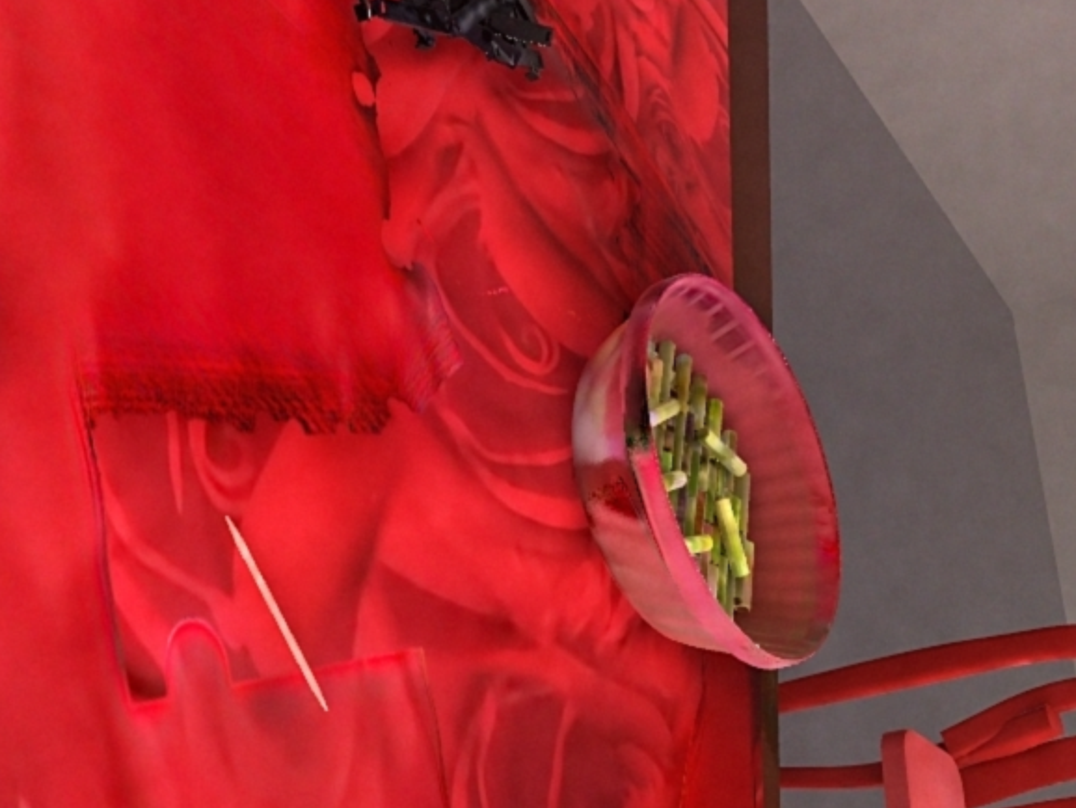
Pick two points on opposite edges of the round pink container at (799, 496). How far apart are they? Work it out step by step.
Physical size ≈ 15.9 cm
Edge pixels: (642, 296), (765, 668)
Size in the image = √((765 − 642)² + (668 − 296)²) = 392 px
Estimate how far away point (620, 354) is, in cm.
52.1
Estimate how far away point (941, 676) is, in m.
1.405
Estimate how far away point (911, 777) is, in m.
1.389
